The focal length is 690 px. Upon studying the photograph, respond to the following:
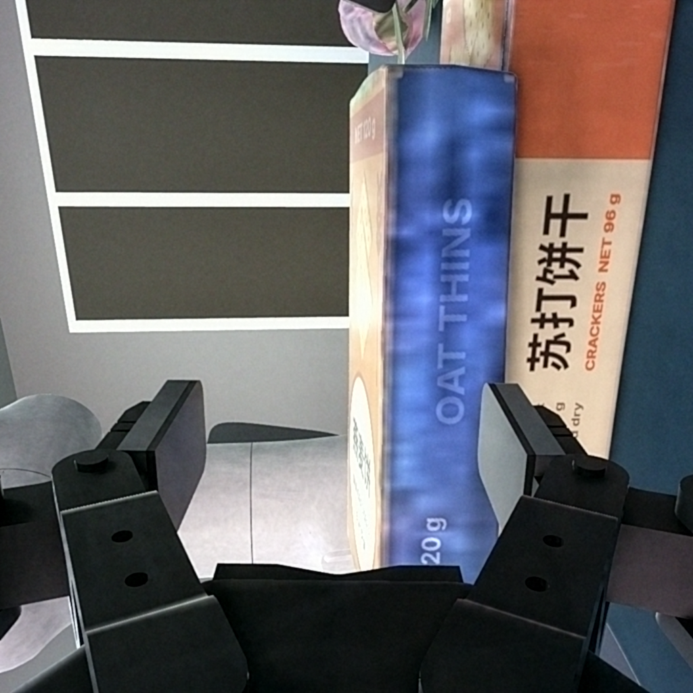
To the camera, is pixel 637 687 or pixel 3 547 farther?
pixel 3 547

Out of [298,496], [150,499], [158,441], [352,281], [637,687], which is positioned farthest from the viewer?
[298,496]

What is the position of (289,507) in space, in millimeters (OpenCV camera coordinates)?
(-45, 127, 545)

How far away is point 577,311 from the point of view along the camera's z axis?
0.239 m

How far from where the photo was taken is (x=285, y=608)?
7.9cm

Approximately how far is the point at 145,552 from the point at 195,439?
0.068m

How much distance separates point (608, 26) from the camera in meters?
0.210

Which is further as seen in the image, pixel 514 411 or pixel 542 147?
pixel 542 147

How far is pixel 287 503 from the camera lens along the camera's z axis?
0.545 metres

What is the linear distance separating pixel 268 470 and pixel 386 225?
38.7cm

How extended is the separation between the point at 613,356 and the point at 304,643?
0.659ft

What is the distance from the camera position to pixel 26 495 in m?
0.110

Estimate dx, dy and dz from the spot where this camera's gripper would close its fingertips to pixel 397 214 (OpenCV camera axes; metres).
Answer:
(0.016, -0.056, 0.049)

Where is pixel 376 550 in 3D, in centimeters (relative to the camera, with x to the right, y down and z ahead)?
(1.0, 6.8, 23.2)

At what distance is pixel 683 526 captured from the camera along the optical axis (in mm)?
103

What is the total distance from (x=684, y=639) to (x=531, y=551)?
4.2cm

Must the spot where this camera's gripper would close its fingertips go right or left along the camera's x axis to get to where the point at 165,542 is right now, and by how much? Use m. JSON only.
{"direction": "left", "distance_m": 0.020}

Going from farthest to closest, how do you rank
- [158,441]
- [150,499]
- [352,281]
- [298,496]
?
1. [298,496]
2. [352,281]
3. [158,441]
4. [150,499]

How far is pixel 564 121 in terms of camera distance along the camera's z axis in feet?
0.716

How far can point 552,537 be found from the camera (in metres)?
0.083

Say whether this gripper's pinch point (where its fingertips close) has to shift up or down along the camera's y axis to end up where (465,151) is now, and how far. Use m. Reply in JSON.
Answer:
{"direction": "up", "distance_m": 0.074}

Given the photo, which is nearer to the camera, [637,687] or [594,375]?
[637,687]

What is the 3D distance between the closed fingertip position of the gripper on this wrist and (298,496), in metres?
0.409

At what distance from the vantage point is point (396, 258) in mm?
205

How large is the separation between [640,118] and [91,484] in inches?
7.84

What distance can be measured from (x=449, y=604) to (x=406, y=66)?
6.30 inches

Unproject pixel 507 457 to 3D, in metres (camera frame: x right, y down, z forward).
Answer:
(0.030, 0.021, 0.129)
